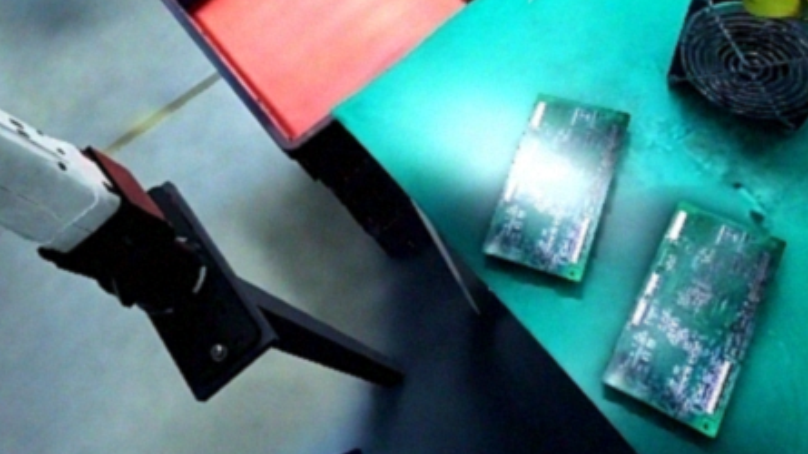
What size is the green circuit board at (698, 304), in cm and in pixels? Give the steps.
Real size ≈ 16.3 cm
Opposite edges: (657, 409), (732, 220)
Apparent size = sqrt((732 - 657)^2 + (409 - 220)^2) = 203 px
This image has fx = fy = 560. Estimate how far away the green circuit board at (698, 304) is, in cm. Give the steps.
Distance from the camera = focal length * real size / apparent size = 560 * 16.3 / 203 = 45.0 cm
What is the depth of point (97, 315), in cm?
135.4
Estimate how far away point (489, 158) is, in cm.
52.8
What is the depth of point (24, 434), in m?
1.264
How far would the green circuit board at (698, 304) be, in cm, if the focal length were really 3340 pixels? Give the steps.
Distance from the camera = focal length * real size / apparent size = 3340 * 16.3 / 203 = 268.2 cm
